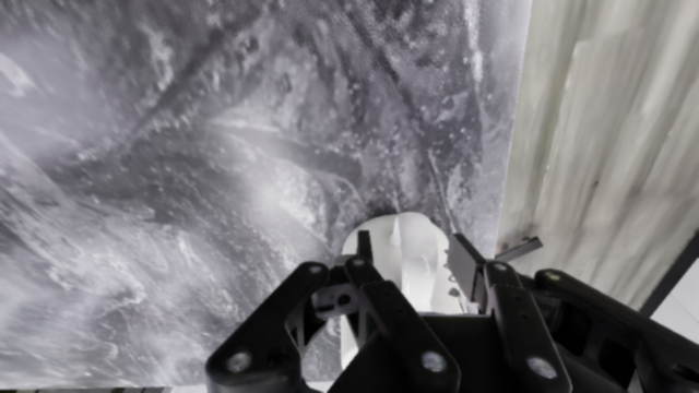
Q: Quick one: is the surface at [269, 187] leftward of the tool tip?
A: yep
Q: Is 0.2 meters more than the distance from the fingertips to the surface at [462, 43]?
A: yep
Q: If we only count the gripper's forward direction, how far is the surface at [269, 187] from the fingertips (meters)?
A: approximately 0.065 meters
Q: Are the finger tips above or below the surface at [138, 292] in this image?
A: above
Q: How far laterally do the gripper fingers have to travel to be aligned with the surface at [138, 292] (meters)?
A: left: 0.292 meters
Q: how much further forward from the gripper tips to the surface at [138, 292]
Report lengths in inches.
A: approximately 4.8 inches
